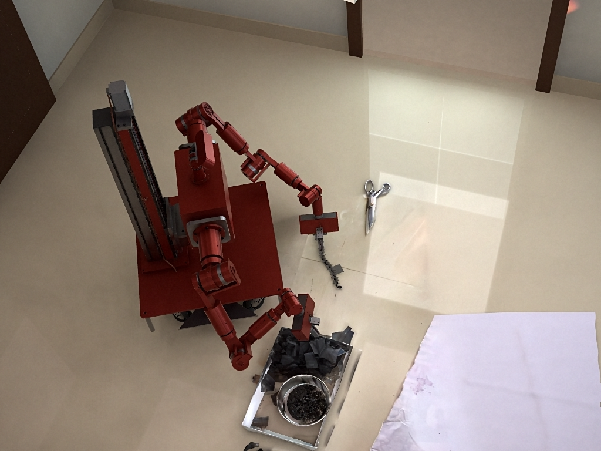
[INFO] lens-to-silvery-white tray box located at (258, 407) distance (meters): 3.43
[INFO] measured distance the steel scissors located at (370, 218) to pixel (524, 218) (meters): 0.67
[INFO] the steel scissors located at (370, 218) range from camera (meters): 3.89
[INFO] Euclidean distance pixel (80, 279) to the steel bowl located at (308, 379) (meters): 1.13
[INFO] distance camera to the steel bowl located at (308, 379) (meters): 3.45
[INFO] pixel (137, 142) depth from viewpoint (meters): 3.00
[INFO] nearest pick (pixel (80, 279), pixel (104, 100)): pixel (80, 279)
